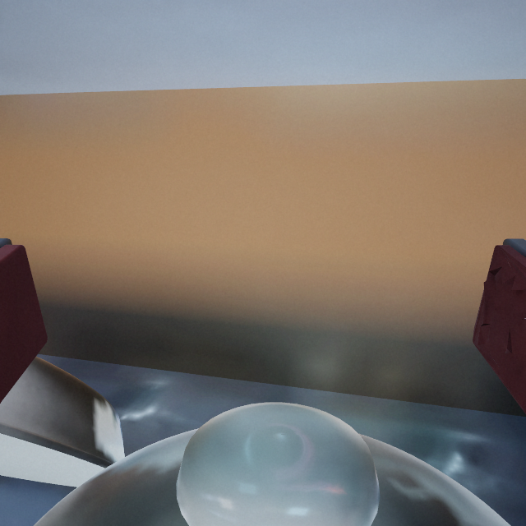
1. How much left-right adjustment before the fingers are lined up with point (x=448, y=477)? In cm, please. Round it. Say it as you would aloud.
Right five centimetres.
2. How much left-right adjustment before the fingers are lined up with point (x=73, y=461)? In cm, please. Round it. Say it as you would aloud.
Left eleven centimetres.
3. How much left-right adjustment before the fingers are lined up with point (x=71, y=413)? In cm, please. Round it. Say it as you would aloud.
Left seven centimetres.
